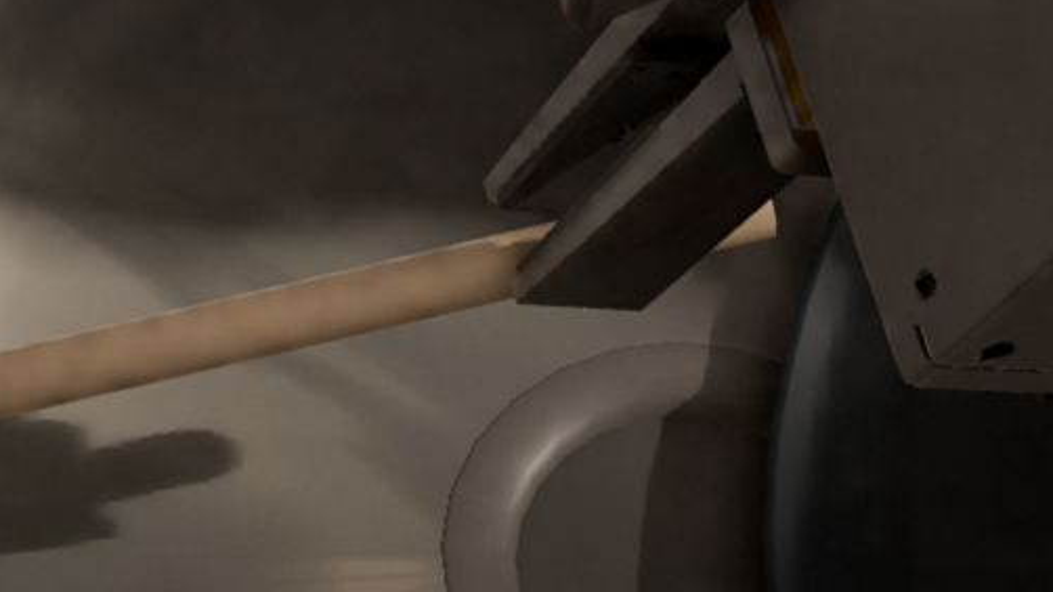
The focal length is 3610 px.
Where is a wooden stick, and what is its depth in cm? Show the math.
Position in the image: (91, 360)
Edges: (227, 298), (242, 362)
Size in the image = √((242 − 227)² + (362 − 298)²) = 66 px
Real size ≈ 1.1 cm
Distance from the camera = focal length × real size / size in the image = 3610 × 1.1 / 66 = 60.2 cm
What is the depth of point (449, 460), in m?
0.667
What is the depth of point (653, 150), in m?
0.554
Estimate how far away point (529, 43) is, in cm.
72.3
